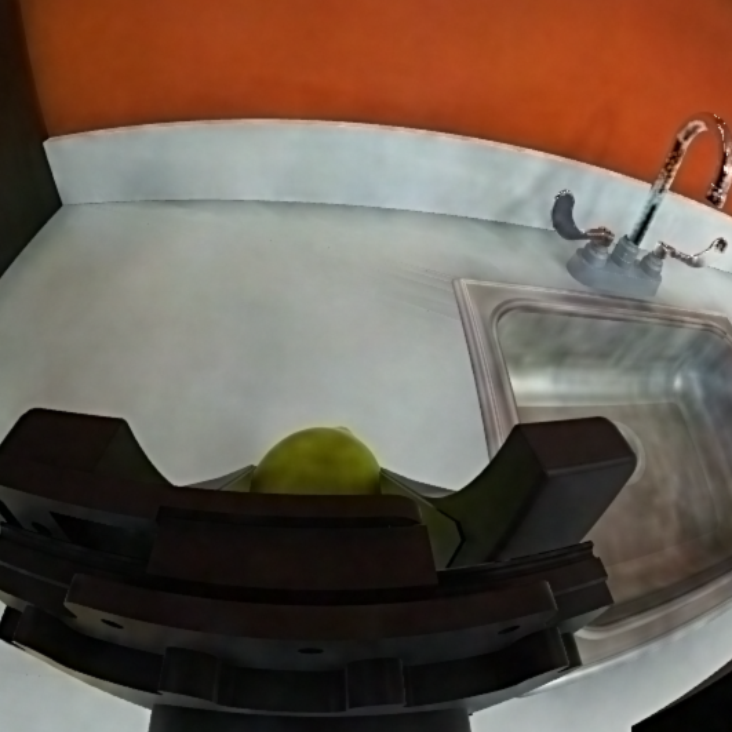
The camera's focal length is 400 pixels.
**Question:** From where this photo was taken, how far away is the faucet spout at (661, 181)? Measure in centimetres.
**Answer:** 32.3 centimetres

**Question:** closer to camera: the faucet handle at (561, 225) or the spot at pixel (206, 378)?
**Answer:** The spot at pixel (206, 378)

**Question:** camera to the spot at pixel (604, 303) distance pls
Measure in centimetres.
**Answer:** 39.6 centimetres

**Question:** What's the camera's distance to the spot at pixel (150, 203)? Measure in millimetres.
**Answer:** 427 millimetres

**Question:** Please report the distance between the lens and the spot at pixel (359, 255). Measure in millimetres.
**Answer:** 397 millimetres

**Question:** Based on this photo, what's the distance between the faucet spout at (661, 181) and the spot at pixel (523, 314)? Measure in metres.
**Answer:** 0.230 metres

